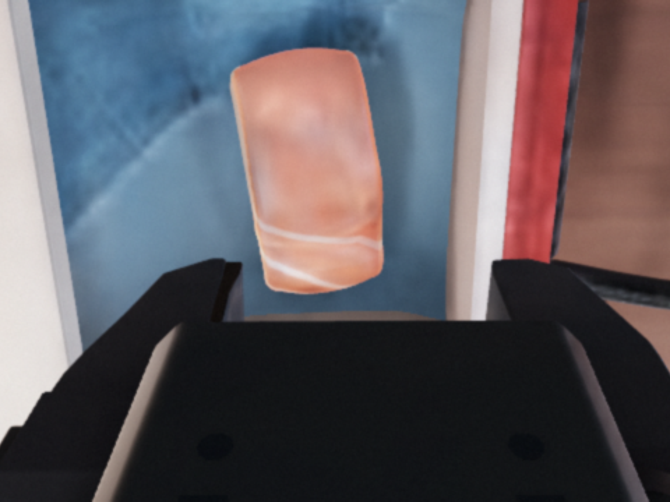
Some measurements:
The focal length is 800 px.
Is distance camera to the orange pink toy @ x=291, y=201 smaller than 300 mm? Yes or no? Yes
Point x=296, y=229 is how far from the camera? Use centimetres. Approximately 17.5 cm.
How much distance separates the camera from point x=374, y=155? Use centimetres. 17.3 cm.
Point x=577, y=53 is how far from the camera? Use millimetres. 174 mm, roughly.
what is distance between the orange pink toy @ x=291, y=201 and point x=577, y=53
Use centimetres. Best guess: 7.0 cm.
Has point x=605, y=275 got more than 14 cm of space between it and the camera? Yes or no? Yes
